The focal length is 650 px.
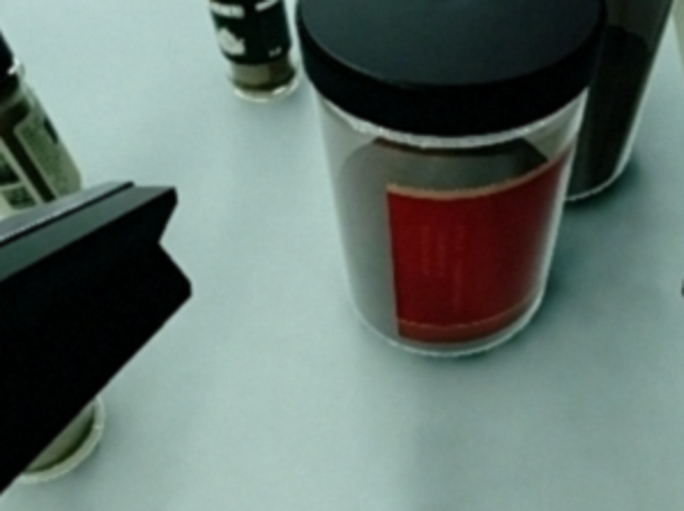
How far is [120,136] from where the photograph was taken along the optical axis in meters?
0.359

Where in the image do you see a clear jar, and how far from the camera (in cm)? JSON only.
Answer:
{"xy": [450, 219], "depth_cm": 18.8}

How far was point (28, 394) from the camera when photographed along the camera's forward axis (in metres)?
0.077

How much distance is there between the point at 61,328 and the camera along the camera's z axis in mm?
88

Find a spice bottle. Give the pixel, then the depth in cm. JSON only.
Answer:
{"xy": [263, 77], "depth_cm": 35.4}

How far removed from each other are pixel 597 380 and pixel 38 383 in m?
0.204

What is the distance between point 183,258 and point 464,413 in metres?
0.142

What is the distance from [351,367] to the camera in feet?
0.817

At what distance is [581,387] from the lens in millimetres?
230

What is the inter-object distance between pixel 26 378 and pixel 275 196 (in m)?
0.242

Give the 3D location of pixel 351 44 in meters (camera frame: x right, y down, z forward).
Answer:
(0.004, -0.052, 0.172)

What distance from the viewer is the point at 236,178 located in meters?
0.329

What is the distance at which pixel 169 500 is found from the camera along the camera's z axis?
0.222m

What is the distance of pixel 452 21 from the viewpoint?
0.576 feet

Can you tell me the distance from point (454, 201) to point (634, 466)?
0.114m

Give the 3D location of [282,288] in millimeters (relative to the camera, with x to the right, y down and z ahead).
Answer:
(-23, 16, 279)
